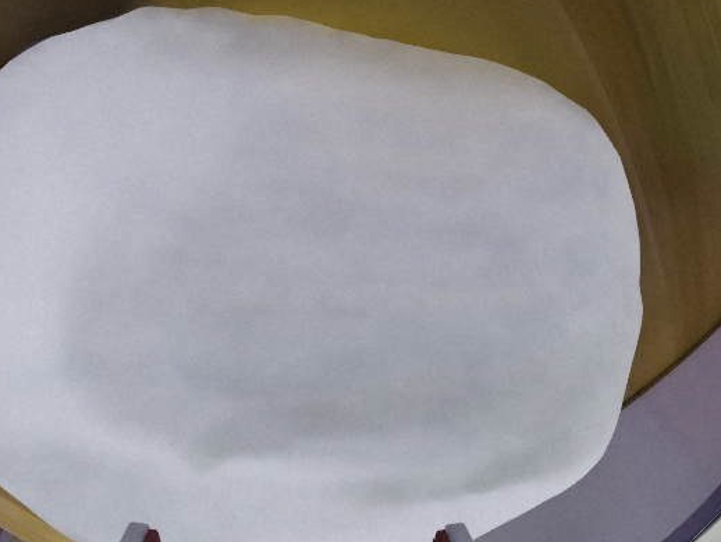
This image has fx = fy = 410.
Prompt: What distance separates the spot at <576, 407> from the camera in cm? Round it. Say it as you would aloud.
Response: Seven centimetres

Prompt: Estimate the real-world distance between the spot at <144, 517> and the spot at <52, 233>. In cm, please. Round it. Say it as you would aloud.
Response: Twelve centimetres

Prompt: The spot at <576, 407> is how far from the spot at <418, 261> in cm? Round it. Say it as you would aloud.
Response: Five centimetres

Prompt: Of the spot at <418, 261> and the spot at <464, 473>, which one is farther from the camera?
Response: The spot at <464, 473>

